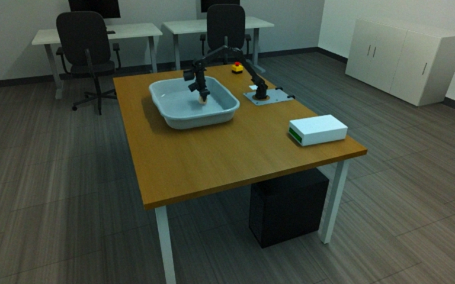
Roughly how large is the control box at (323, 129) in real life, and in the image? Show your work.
Physical size ≈ 29.1 cm
Edges: (290, 134), (345, 126)
Apparent size = √((345 - 290)² + (134 - 126)²) = 56 px
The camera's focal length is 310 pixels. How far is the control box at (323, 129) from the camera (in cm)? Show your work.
Distance from the camera = focal length · physical size / apparent size = 310 · 29.1 / 56 = 161.1 cm
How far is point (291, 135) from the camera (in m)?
1.717
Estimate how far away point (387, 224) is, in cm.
215.1
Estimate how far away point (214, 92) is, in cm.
219.0
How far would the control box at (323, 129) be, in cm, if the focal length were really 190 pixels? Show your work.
Distance from the camera = focal length · physical size / apparent size = 190 · 29.1 / 56 = 98.7 cm
